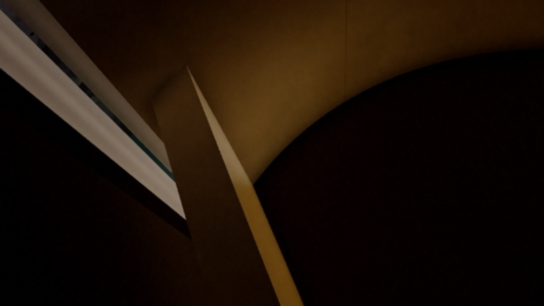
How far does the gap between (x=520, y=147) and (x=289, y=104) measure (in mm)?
123

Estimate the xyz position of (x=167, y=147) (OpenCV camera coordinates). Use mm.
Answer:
(-30, -2, 98)

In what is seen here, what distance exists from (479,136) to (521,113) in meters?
0.027

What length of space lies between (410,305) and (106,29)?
0.521ft

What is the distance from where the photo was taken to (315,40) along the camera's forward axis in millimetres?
160

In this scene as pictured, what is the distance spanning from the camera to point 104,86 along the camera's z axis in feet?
0.319

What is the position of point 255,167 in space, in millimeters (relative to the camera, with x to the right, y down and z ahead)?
(-9, 8, 191)

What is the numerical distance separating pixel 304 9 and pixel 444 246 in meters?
0.126

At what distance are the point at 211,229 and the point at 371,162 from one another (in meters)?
0.130

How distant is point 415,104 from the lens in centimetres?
20.5

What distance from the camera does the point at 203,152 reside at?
0.311 ft

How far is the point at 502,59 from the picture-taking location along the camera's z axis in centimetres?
21.0

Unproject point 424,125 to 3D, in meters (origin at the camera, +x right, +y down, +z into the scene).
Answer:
(0.087, -0.016, 0.197)

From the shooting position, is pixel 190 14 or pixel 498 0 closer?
pixel 190 14

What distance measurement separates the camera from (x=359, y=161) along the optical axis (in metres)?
0.193

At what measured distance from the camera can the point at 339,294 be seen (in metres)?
0.163

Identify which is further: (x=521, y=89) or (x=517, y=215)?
(x=521, y=89)

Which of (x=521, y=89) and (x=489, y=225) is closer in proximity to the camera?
(x=489, y=225)

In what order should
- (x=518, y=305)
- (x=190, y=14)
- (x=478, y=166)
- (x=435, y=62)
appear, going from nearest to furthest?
(x=190, y=14) < (x=518, y=305) < (x=478, y=166) < (x=435, y=62)

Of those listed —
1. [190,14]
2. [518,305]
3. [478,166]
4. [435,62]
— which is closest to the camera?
[190,14]

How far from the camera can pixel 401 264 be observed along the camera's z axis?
16.4 cm

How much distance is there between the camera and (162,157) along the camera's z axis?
0.139m

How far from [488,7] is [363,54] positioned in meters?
0.070
